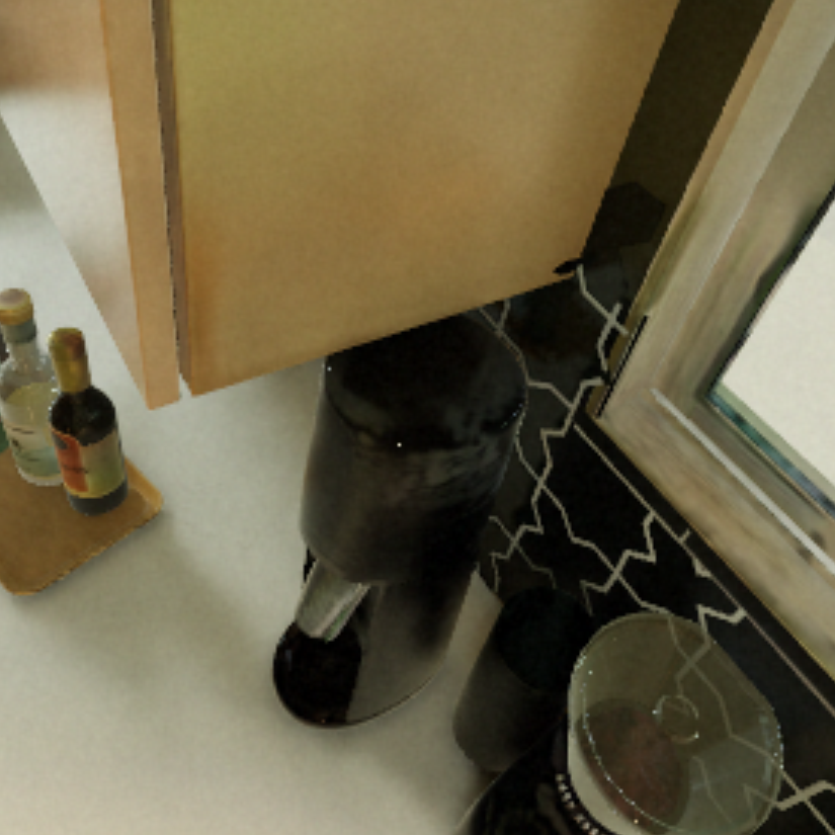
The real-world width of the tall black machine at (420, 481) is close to 14.1 cm.
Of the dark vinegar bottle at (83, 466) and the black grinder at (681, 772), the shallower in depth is the black grinder.
